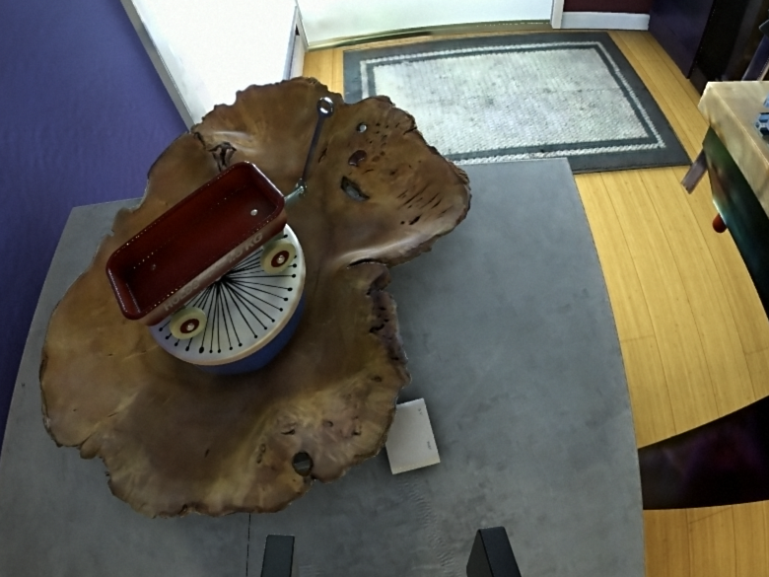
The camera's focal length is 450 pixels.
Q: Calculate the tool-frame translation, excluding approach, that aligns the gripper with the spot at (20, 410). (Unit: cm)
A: 26.7 cm to the left, 9.6 cm down.
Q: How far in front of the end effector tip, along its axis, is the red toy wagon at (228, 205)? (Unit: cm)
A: 16.7 cm.
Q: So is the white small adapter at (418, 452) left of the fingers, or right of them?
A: Right.
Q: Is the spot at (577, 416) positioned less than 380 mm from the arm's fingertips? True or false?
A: True.
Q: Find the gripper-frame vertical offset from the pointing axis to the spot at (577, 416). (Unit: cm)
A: 4.6 cm down.
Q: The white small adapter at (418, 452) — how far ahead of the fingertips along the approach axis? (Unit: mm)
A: 104 mm.
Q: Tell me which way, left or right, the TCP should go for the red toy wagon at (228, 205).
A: Left.
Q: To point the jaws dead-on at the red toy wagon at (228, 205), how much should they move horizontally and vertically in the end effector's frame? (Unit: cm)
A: 7.6 cm to the left, 6.2 cm up.
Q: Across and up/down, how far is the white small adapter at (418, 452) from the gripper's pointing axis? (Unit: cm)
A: 2.9 cm to the right, 5.7 cm down.
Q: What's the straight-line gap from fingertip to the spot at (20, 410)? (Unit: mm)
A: 323 mm.
